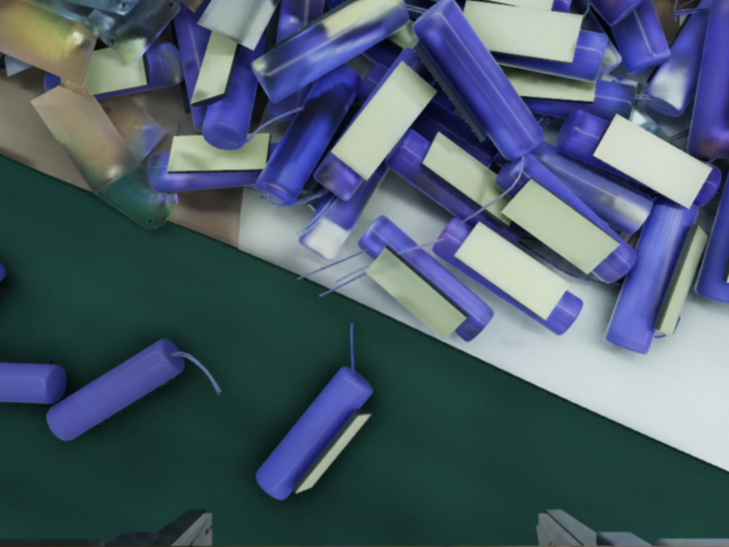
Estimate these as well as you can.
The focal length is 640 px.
The depth of the labelled purple-blue cylinder @ x=553, y=219 is 25 cm.
Relative to the camera, point x=386, y=534 sits at a depth of 30 cm.
From the lens, point x=584, y=292 is about 29 cm away.
Between point x=301, y=315 and point x=667, y=86, the one that lies farther from the camera is point x=301, y=315.
Measured from the camera, the farther of point x=483, y=294 and point x=435, y=62 is point x=483, y=294.
